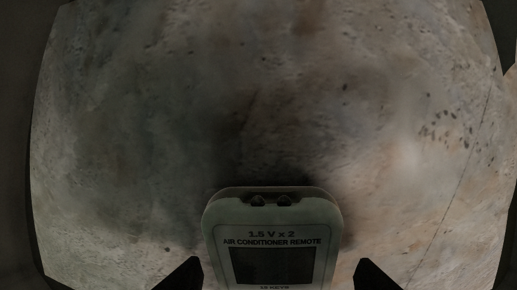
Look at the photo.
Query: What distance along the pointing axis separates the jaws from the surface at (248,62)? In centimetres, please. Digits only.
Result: 1.2
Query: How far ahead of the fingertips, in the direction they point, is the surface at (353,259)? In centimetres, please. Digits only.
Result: 1.3
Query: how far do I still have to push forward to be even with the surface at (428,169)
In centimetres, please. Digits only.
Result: 1.2
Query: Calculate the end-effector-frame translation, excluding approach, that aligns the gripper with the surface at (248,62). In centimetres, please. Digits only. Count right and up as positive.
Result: (-0.8, +8.6)
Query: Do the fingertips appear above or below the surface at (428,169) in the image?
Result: below
